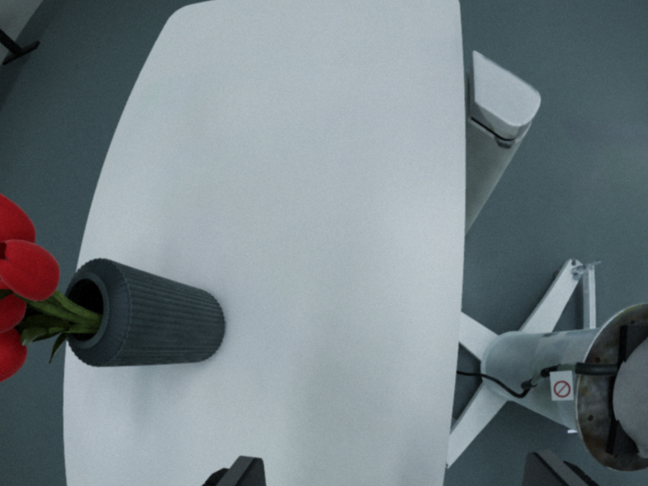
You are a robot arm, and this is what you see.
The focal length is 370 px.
Which side of the fingers is the dark grey vase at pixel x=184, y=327 on, and how far over?
=> Left 0.197 meters.
lateral delta fingertips to the spot at pixel x=24, y=213
=> Left 0.230 meters.
Teleop check — nudging the hand 0.1 meters forward, would it still be short of the dark grey vase? True or false?
=> True.
What about the spot at pixel x=334, y=382, within 0.44 meters of the jaw tips? True or false?
=> True.
How far left or right should I steer the arm to line up with the spot at pixel x=241, y=394?
=> Left 0.170 meters.
